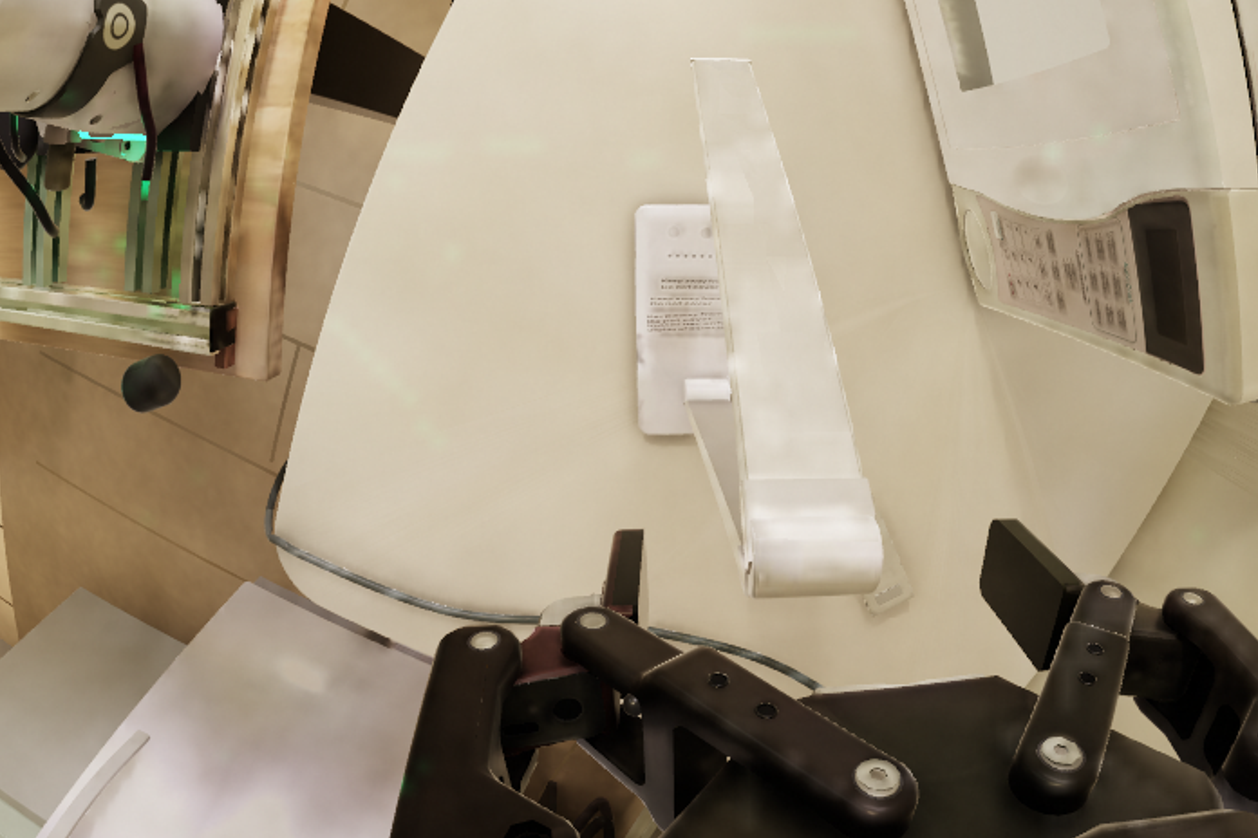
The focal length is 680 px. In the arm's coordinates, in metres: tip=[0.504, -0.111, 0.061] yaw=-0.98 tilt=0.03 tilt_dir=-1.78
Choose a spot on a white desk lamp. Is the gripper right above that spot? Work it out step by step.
White desk lamp: at (761, 389)
Where the gripper would land: (808, 527)
Error right in the image ~ -0.009 m
Error up in the image ~ 0.029 m
Image right, in the arm's axes = (cos(yaw), sin(yaw)) = (cos(-0.98), sin(-0.98)) = (0.557, -0.830)
Image up, in the arm's axes = (-sin(yaw), cos(yaw)) = (0.830, 0.557)
Move = error right * image right + error up * image up = -0.009 * (0.557, -0.830) + 0.029 * (0.830, 0.557) = (0.019, 0.024) m
Goal = tip + move = (0.504, -0.111) + (0.019, 0.024) = (0.523, -0.087) m
Length of the move = sqrt(0.019**2 + 0.024**2) = 0.031 m
Lined up (within 0.02 m)? 0.031 >= 0.02, so no
